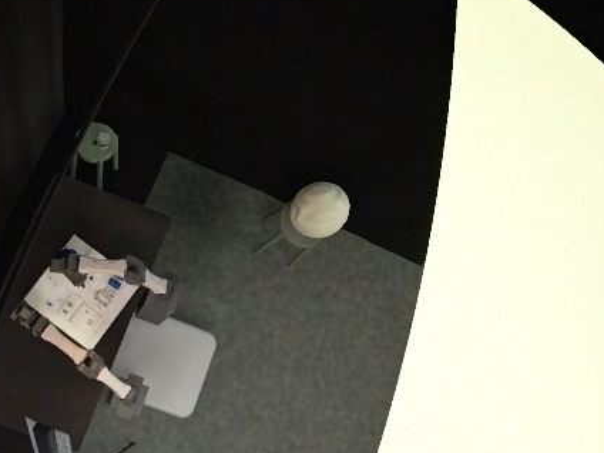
Q1. What's the straight distance from pixel [154, 348] over to pixel [53, 222] (m)? Number only.
A1. 0.93

Q2. I want to know how far pixel [140, 254] is from the camera. (in m) Number only.
A2. 2.25

Q3. Pixel [53, 222] further away than pixel [147, 382]?
A3. nope

Q4. pixel [14, 369] further than 1.5 m from cam
A4. yep

